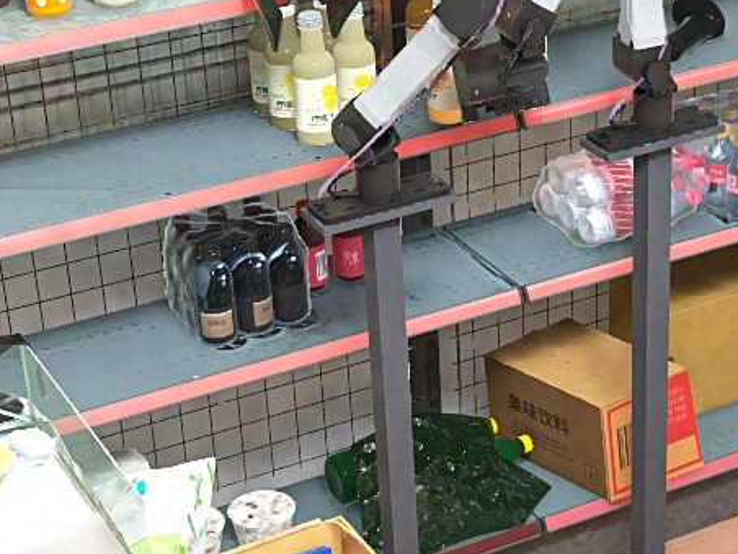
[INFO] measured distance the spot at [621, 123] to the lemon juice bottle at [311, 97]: 46 centimeters
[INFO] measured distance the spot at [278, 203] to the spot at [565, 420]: 62 centimeters
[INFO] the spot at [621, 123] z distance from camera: 294 centimeters
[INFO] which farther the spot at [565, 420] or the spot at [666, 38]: the spot at [565, 420]
